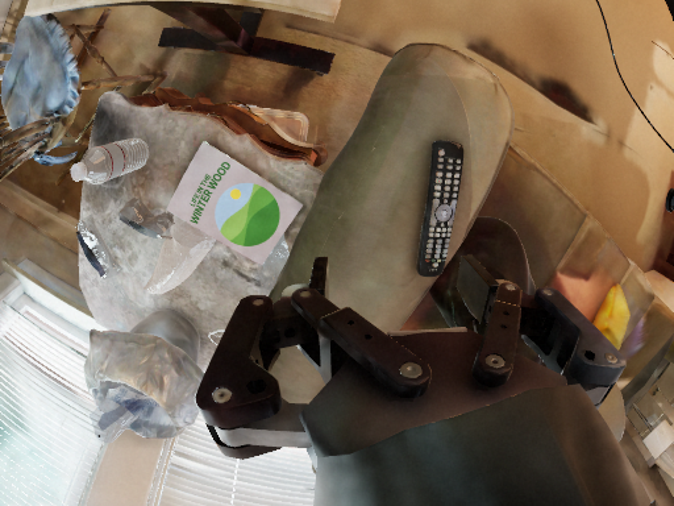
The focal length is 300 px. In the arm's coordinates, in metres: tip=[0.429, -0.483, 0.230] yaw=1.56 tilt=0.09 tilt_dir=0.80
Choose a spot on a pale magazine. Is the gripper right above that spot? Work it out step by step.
Pale magazine: pixel (250, 218)
Spot straight below the gripper: (346, 168)
Gap right in the image ≈ -0.179 m
Gap up in the image ≈ -0.100 m
Image right, in the arm's axes = (cos(yaw), sin(yaw)) = (cos(1.56), sin(1.56)) = (0.011, 1.000)
Image up, in the arm's axes = (-sin(yaw), cos(yaw)) = (-1.000, 0.011)
Move = gap right × image right + gap up × image up = -0.179 × (0.011, 1.000) + (-0.100) × (-1.000, 0.011) = (0.098, -0.180) m
New position = tip + move = (0.429, -0.483) + (0.098, -0.180) = (0.527, -0.663) m
Length of the move = √(0.098² + (-0.180)²) = 0.205 m
Lined up (within 0.02 m)? 0.205 ≥ 0.02, so no
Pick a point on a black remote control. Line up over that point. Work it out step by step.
Black remote control: pixel (450, 154)
Spot straight below the gripper: (346, 168)
Gap right in the image ≈ 0.138 m
Gap up in the image ≈ 0.036 m
Image right, in the arm's axes = (cos(yaw), sin(yaw)) = (cos(1.56), sin(1.56)) = (0.011, 1.000)
Image up, in the arm's axes = (-sin(yaw), cos(yaw)) = (-1.000, 0.011)
Move = gap right × image right + gap up × image up = 0.138 × (0.011, 1.000) + 0.036 × (-1.000, 0.011) = (-0.034, 0.138) m
New position = tip + move = (0.429, -0.483) + (-0.034, 0.138) = (0.395, -0.345) m
Length of the move = √((-0.034)² + 0.138²) = 0.142 m
Lined up before the move (within 0.02 m)? 0.142 ≥ 0.02, so no
